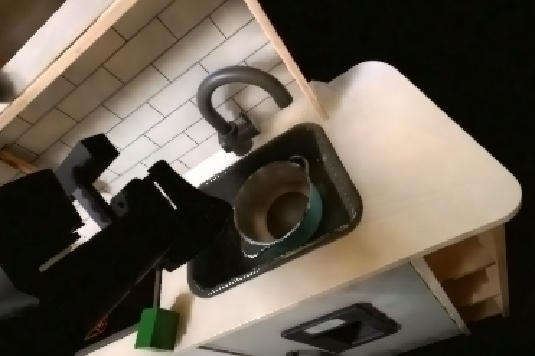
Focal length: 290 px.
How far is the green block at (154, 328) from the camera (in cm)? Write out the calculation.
True size ≈ 4.5 cm
Edges: (138, 326), (177, 332)
Size in the image = √((177 - 138)² + (332 - 326)²) = 39 px
Depth = focal length × true size / size in the image = 290 × 4.5 / 39 = 33.5 cm
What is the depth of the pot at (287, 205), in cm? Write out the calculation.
True size ≈ 12.1 cm
Edges: (235, 222), (318, 194)
Size in the image = √((318 - 235)² + (222 - 194)²) = 88 px
Depth = focal length × true size / size in the image = 290 × 12.1 / 88 = 39.9 cm
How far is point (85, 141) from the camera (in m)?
0.245
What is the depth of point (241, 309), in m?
0.312
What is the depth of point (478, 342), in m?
0.581
